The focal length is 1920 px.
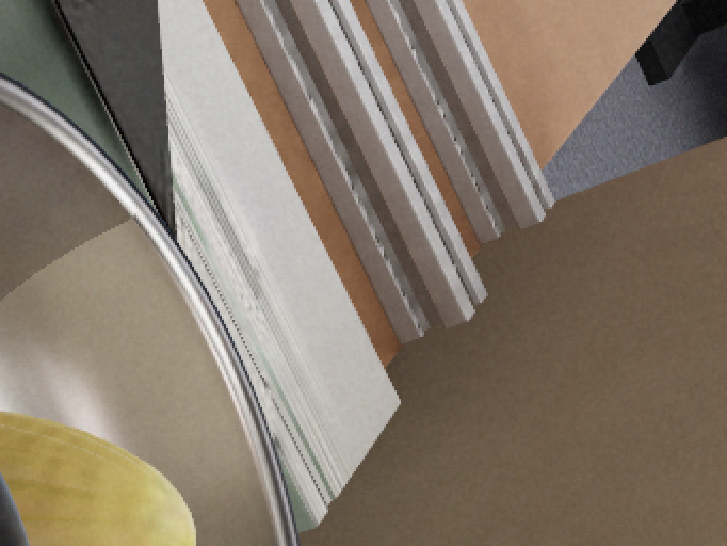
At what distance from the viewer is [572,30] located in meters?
0.713

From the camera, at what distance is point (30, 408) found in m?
0.222

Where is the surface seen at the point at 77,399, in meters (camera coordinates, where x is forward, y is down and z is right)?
(0.224, 0.015, -0.034)

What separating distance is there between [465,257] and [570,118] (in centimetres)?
19.7

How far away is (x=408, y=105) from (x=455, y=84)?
0.048ft

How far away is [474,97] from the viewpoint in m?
0.542

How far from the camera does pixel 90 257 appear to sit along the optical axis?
219mm

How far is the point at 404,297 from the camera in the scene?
48.0 cm

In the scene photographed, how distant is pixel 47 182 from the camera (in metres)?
0.211

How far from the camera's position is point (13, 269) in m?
0.217

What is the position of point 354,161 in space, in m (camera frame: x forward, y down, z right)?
(0.478, -0.028, -0.002)

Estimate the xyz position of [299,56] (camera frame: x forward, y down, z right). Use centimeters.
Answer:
(47.3, -5.4, -1.6)

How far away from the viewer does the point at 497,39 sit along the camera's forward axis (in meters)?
0.635

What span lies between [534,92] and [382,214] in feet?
0.598

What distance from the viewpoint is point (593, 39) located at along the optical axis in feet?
2.409
